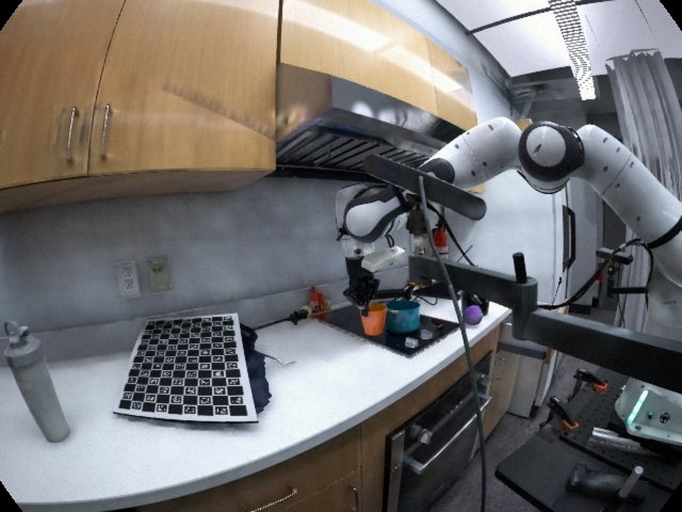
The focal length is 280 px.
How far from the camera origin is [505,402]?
124.9 centimetres

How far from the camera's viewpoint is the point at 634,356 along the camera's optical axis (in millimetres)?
90

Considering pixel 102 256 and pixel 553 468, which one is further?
pixel 102 256

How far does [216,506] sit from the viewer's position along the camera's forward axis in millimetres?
312

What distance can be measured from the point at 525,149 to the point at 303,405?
61.7 centimetres

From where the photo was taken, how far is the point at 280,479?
39.1cm

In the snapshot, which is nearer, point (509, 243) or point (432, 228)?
point (509, 243)

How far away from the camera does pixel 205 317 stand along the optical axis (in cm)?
74.4

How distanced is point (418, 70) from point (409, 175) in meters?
0.968

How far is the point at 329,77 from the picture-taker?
452mm

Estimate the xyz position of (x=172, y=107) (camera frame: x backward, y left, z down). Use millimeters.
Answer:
(-472, 364, -321)

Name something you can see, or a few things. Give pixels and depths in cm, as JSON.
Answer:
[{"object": "tall white panel", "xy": [562, 257], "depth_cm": 114.1}, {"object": "grey bottle", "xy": [43, 369], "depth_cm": 26.3}, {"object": "checkerboard panel", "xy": [197, 353], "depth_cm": 58.3}, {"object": "door", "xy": [205, 73], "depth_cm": 50.3}, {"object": "orange container", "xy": [378, 314], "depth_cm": 77.0}]

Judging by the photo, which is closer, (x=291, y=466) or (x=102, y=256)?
(x=291, y=466)

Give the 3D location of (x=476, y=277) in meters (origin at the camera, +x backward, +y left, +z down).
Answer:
(-0.235, -0.124, 0.020)

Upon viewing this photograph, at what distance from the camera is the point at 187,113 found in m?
0.495

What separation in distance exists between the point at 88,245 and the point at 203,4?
763 millimetres

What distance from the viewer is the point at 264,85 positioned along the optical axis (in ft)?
1.969

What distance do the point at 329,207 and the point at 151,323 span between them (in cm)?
82.2
